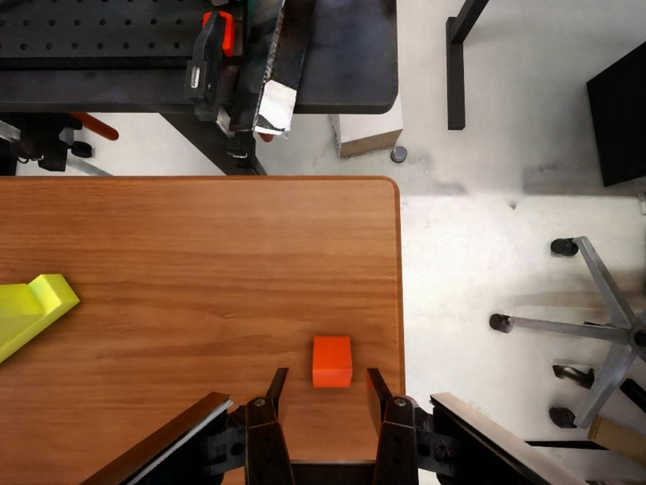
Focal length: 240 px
Q1. Is the distance from the camera to the grey chair at pixel (635, 332) smaller than the distance from the camera to the long yellow block at pixel (51, 295)? Return JSON.
A1. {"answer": false}

Q2. Find the distance between the surface at (62, 473) and the camera. Answer in centimeters. Return JSON.
A2. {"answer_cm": 18.3}

Q3. What's the range from the camera to the surface at (216, 218) in centimeters? Return JSON.
A3. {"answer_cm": 20.3}

